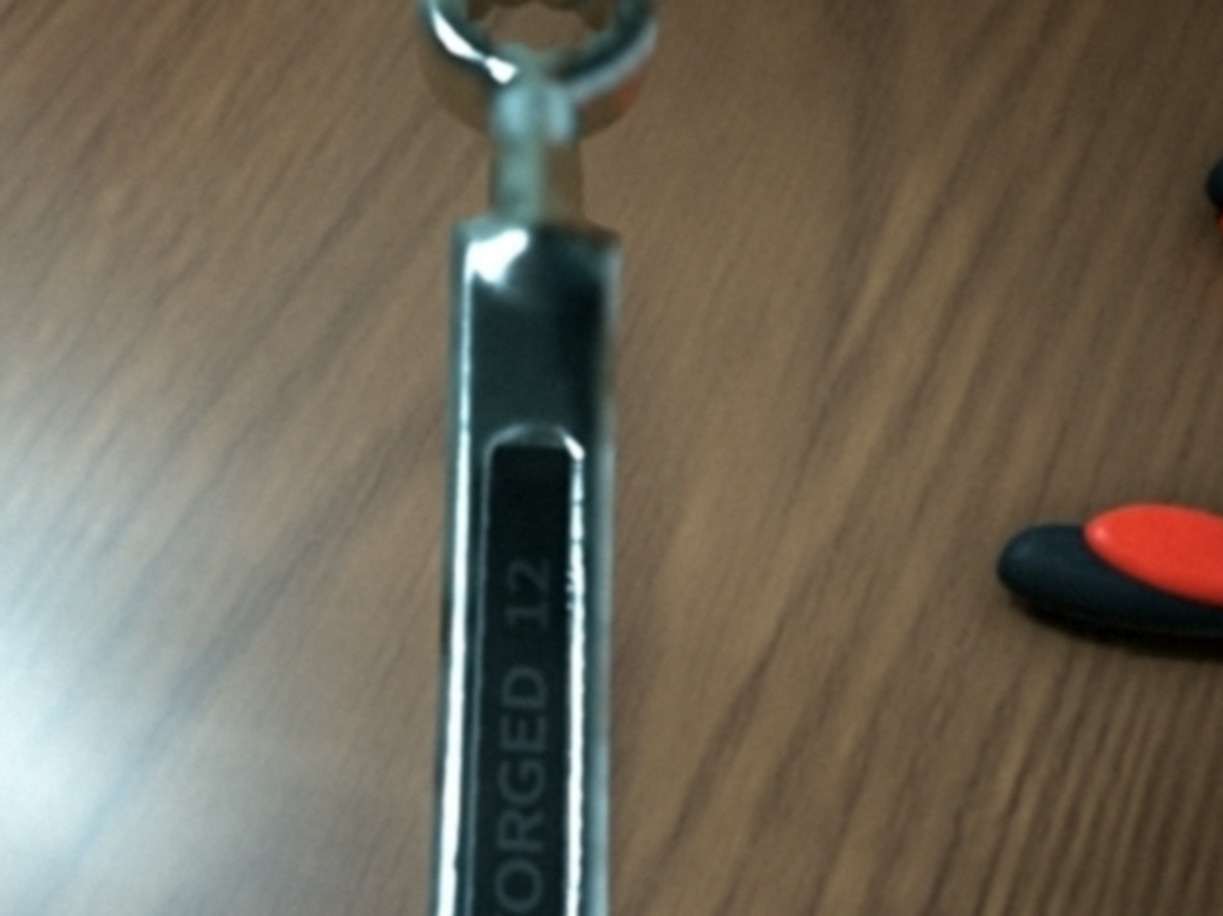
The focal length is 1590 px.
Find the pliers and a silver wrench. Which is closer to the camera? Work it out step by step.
Pliers: at (1198, 593), depth ≈ 23.6 cm
Silver wrench: at (510, 895), depth ≈ 9.0 cm
Depths: 9.0 < 23.6
Answer: silver wrench
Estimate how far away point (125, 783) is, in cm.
23.8
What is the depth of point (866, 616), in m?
0.250
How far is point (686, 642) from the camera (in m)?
0.248
